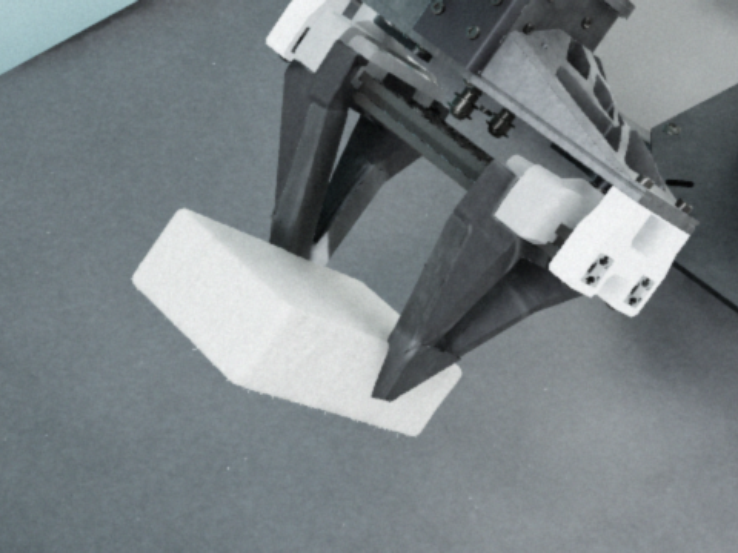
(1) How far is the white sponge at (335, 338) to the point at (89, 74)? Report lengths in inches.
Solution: 16.7
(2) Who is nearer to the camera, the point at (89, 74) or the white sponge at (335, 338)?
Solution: white sponge at (335, 338)
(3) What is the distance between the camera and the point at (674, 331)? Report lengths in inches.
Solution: 30.2
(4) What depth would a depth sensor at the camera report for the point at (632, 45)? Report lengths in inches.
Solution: 36.4
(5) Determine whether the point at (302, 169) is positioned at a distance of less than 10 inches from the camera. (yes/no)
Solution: No
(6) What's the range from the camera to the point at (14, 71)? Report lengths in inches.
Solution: 35.4
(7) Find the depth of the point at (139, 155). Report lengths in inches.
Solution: 33.5
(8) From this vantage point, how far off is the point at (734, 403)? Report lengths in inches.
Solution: 28.9
